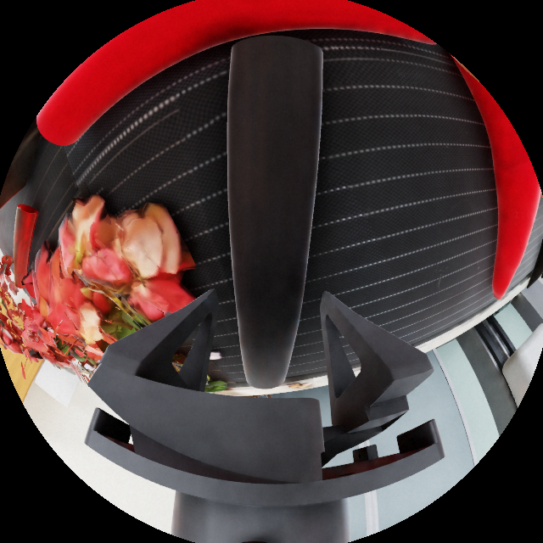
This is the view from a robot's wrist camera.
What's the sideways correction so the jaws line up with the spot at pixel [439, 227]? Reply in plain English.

For the spot at pixel [439, 227]: 135mm right.

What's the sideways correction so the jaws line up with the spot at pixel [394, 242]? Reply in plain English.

For the spot at pixel [394, 242]: 91mm right.

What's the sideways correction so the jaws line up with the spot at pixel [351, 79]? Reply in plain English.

For the spot at pixel [351, 79]: 46mm right.

